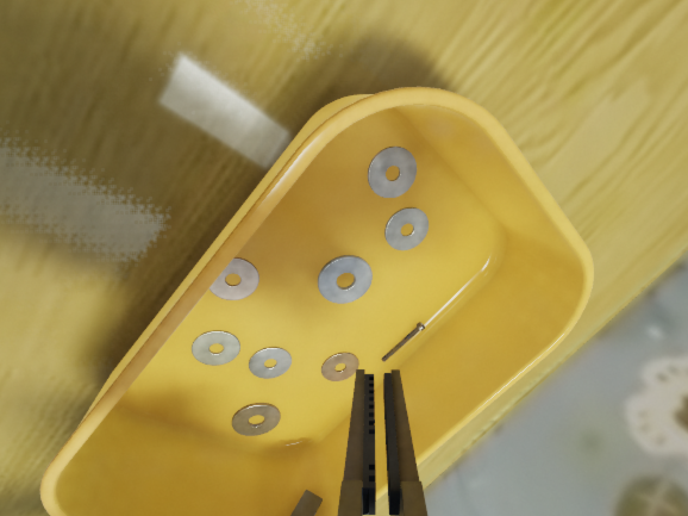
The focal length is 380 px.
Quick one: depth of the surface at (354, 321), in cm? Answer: about 22.6 cm
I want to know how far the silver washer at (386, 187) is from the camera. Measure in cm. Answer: about 18.7 cm
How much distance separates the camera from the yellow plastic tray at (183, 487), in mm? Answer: about 209 mm
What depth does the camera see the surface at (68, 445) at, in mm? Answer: about 142 mm
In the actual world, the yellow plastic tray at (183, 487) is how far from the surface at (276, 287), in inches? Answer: about 4.9 in
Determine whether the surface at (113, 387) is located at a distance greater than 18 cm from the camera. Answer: no
